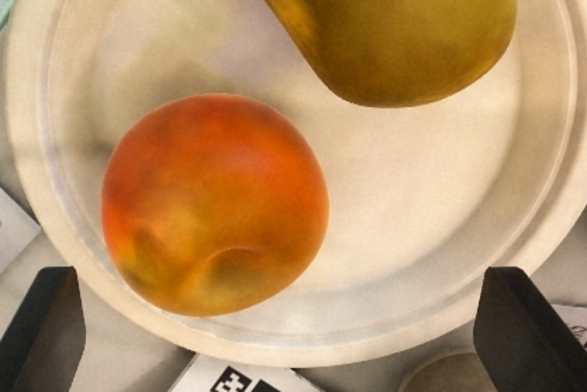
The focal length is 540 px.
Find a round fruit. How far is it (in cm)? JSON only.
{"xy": [206, 206], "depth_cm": 14.6}
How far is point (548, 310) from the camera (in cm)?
9.9
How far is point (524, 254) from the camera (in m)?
0.21
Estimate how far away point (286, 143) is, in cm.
16.1
